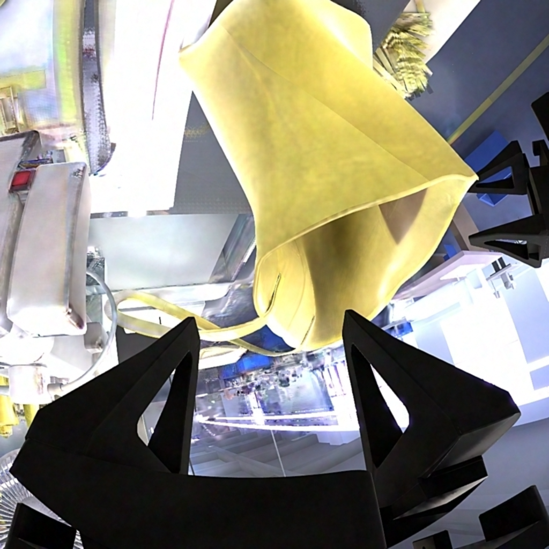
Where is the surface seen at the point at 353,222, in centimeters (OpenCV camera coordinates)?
(11.1, -7.4, 38.9)

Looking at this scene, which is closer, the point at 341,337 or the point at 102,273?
the point at 341,337

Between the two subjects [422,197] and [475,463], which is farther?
[422,197]

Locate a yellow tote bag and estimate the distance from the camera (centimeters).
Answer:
[269, 78], 10.7 centimeters

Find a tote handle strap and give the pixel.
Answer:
[139, 324]

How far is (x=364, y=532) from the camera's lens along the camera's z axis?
2.7 cm

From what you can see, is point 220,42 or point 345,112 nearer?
point 345,112

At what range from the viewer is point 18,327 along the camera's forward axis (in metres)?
0.142

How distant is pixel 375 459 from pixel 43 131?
42.5 centimetres

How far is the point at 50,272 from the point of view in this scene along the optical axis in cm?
13.9

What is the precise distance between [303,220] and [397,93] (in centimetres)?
9.8

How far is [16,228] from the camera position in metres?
0.142

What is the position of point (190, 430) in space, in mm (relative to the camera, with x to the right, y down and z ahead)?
(-32, 60, 94)

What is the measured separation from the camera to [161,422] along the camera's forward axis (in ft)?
0.292

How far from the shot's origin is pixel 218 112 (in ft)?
0.511

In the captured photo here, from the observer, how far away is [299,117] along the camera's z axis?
0.103 m

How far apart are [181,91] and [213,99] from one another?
0.162m

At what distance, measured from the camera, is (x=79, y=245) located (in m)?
0.169

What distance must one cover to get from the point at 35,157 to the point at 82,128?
100mm
